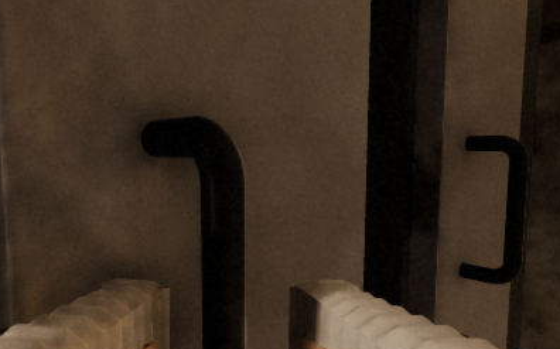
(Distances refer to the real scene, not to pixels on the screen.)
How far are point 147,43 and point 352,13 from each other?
94 mm

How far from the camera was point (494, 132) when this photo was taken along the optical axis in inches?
12.65

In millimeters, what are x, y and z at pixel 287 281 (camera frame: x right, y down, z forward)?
(2, 39, 148)

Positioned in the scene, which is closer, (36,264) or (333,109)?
(36,264)

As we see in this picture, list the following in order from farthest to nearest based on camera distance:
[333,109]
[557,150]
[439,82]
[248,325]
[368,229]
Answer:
[557,150], [368,229], [439,82], [333,109], [248,325]

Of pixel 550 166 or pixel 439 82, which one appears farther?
pixel 550 166

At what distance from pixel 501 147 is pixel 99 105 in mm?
252

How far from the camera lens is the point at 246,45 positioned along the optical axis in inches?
5.07

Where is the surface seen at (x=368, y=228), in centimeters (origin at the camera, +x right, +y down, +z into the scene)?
(8.7, 5.5, 42.2)

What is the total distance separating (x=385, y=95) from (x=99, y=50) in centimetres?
34.4

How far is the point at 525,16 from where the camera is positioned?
13.91 inches

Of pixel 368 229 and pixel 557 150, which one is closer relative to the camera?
pixel 368 229

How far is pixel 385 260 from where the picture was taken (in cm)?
41.1

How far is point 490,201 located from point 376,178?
0.110m

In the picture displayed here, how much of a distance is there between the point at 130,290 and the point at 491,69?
1.008ft

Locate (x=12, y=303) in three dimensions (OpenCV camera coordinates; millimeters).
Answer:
(-60, 29, 83)

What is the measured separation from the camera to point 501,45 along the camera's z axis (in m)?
0.321

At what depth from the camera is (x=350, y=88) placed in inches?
6.66

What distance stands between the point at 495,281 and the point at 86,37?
0.911ft

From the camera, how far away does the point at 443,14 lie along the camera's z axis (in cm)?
25.9

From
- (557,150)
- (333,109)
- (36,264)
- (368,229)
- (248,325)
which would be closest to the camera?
(36,264)

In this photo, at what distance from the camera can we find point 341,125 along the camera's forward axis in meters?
0.166

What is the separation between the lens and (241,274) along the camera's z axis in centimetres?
8.6
